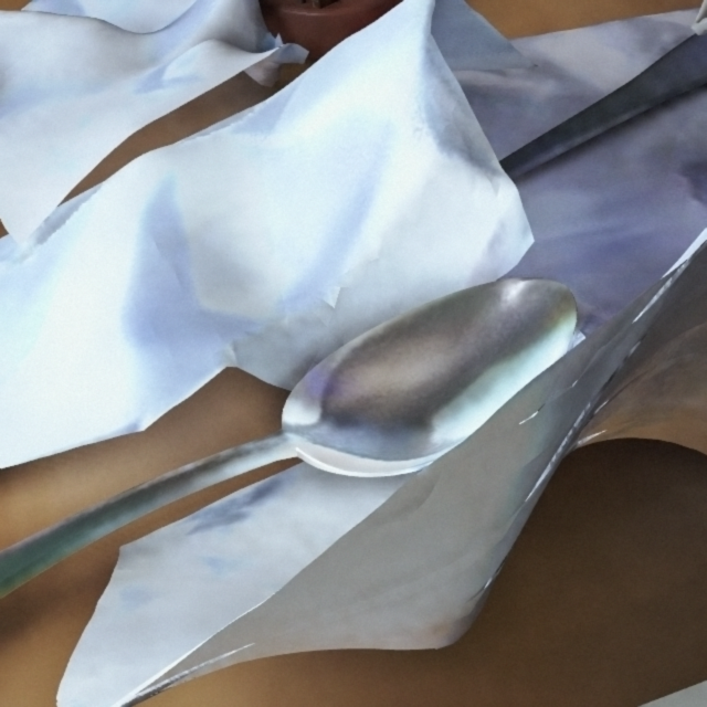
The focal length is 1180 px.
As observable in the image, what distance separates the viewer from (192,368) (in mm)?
240

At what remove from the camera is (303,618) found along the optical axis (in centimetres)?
14.1

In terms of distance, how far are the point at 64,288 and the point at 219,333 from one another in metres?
0.051

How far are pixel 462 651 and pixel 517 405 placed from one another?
0.314 ft

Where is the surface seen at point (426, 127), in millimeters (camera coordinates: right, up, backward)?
(16, 50, -260)

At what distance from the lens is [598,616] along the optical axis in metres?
0.204

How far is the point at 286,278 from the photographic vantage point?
0.864 ft

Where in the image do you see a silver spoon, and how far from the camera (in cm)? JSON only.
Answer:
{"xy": [455, 344], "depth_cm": 25.0}

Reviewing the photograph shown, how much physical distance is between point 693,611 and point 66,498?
126mm

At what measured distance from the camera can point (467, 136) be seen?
25.9 cm

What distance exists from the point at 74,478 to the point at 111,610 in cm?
5.3

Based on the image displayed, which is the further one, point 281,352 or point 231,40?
point 231,40

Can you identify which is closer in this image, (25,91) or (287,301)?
(287,301)

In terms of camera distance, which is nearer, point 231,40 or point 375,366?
point 375,366

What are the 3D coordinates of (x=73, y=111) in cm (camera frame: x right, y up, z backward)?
(-8.0, 7.0, -34.0)

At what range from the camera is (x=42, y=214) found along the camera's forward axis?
30.5 centimetres

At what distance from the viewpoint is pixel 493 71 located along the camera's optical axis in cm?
35.2

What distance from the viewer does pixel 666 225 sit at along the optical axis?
0.922 ft
